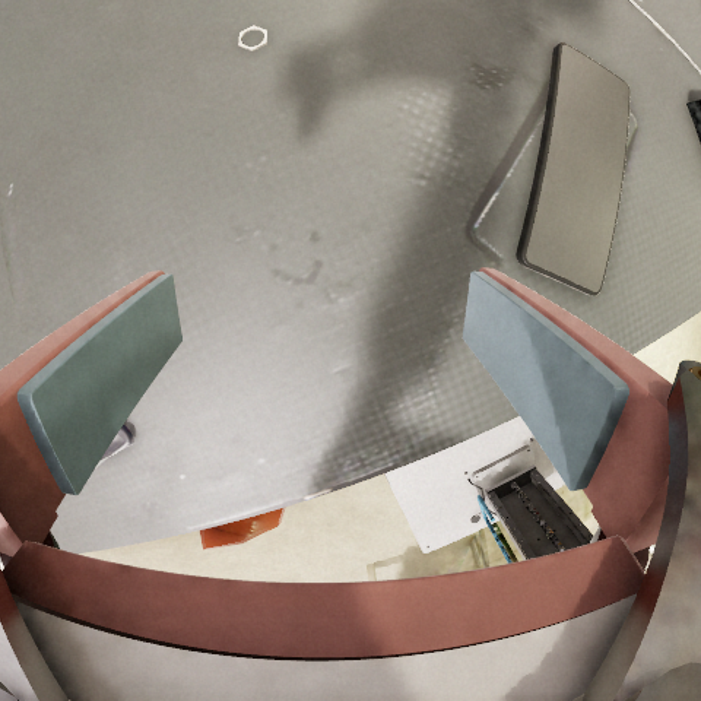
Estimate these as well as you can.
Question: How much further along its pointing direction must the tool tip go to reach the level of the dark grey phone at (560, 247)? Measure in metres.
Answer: About 0.110 metres.

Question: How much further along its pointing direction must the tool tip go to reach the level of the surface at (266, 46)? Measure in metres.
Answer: About 0.147 metres.

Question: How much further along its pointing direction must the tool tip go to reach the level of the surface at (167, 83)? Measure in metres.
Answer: About 0.143 metres.

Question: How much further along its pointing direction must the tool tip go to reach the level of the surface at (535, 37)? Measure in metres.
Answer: About 0.153 metres.

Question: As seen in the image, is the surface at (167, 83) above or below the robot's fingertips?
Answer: Above.

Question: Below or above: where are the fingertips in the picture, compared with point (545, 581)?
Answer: Above.

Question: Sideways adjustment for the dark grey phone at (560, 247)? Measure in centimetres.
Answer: 15.4 centimetres right.

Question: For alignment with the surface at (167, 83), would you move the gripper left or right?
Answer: Left.

